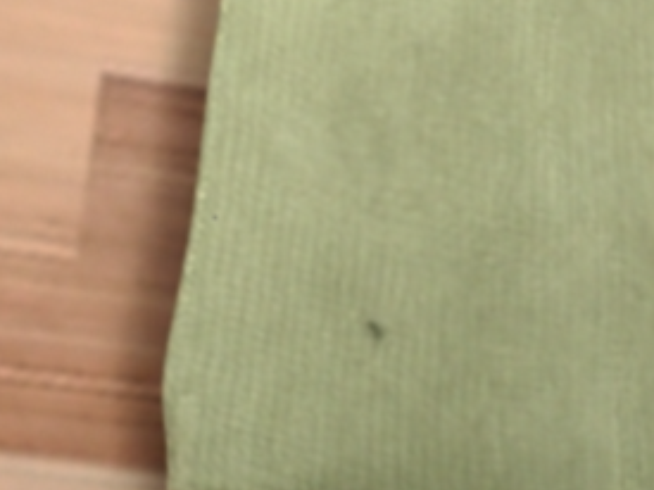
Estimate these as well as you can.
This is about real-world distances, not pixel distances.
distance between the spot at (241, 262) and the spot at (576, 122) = 6 centimeters
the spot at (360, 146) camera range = 20 centimeters
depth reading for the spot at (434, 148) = 21 centimeters
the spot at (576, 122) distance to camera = 21 centimeters
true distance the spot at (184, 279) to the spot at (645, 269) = 7 centimeters
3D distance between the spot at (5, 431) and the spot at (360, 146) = 7 centimeters
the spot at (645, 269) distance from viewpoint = 21 centimeters
